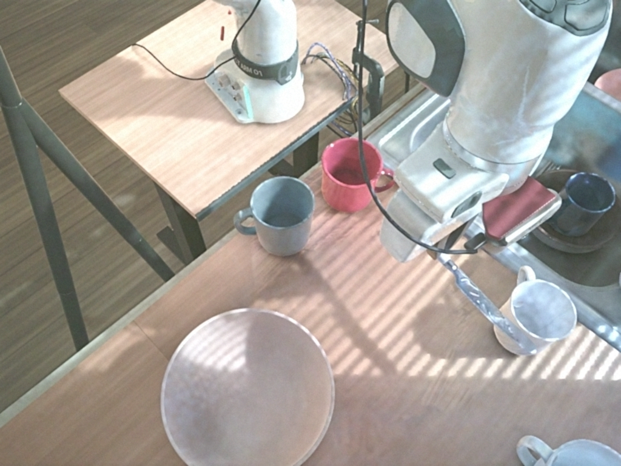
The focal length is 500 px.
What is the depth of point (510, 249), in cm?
75.1
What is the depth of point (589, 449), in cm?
55.3
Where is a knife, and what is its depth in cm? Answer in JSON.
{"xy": [486, 304], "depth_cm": 58.4}
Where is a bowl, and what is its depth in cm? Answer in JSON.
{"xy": [251, 384], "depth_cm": 63.5}
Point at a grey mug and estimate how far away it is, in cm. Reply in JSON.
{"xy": [284, 221], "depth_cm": 76.4}
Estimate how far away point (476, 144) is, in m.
0.407
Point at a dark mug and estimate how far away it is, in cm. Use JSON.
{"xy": [594, 191], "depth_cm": 95.4}
